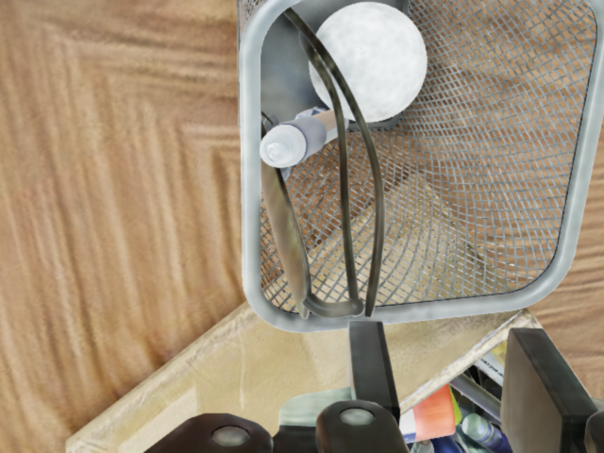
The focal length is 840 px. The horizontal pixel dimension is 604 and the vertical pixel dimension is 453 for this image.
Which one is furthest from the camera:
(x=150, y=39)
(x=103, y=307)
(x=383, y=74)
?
(x=103, y=307)

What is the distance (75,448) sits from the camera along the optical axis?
1.205 feet

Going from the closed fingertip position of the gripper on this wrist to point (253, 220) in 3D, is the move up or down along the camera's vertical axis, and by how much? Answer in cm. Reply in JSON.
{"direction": "up", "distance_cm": 3.1}

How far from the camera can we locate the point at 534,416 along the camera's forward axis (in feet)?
0.480

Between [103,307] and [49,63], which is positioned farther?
[103,307]

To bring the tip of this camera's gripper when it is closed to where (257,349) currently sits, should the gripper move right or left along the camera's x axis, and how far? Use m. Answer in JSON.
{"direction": "left", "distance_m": 0.046}

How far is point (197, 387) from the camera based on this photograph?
34.2 cm

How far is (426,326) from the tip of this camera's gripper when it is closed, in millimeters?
116

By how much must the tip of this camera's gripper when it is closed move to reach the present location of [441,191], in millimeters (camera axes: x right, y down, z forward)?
(22, -42, 130)

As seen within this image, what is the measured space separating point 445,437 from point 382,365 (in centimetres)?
22.8

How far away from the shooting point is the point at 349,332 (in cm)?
15.9

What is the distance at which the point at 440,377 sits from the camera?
0.264m

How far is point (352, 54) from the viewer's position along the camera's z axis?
0.925 feet

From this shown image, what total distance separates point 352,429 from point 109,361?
264mm

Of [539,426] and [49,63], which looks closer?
[539,426]

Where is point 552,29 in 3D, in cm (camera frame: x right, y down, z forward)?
(10.3, -8.1, 34.0)

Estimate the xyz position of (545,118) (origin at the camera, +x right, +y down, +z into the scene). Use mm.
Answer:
(106, -47, 359)

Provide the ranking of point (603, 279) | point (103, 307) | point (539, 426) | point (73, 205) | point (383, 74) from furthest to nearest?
point (603, 279)
point (103, 307)
point (73, 205)
point (383, 74)
point (539, 426)

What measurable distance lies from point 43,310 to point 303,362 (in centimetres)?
11.4

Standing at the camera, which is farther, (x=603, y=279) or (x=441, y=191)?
(x=603, y=279)

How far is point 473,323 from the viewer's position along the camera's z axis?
0.890 feet

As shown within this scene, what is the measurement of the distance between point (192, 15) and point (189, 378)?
5.81 inches

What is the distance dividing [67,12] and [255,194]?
126 mm

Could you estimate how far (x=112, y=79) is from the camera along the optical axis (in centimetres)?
30.8

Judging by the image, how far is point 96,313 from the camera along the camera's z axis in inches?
13.88

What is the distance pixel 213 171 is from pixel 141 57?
0.177 ft

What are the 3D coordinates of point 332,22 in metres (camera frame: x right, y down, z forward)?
(0.011, -0.071, 0.290)
